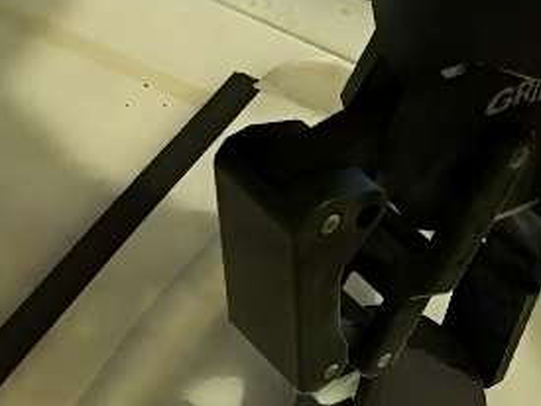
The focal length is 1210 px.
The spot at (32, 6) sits 38.9 cm from the camera.
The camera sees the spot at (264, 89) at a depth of 40.1 cm.
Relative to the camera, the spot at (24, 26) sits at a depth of 38.5 cm.
